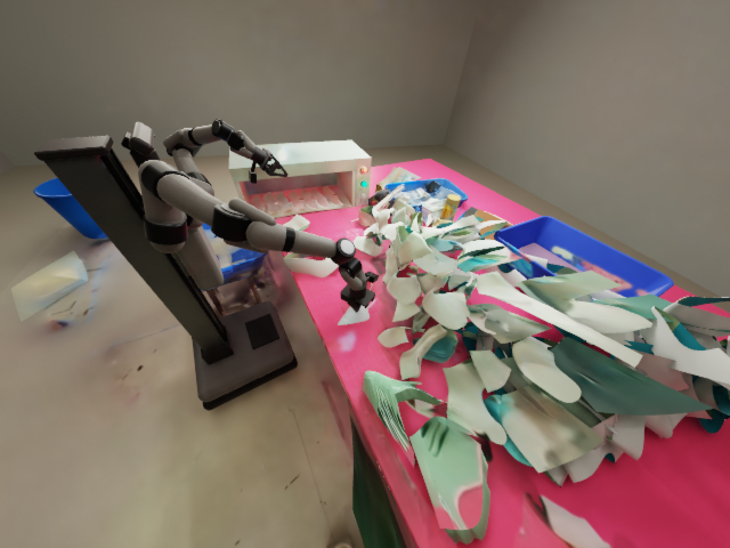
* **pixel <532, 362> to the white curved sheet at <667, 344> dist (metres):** 0.339
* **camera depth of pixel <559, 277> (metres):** 0.725
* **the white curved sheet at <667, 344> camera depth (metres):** 0.588
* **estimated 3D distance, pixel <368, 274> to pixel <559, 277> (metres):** 0.590
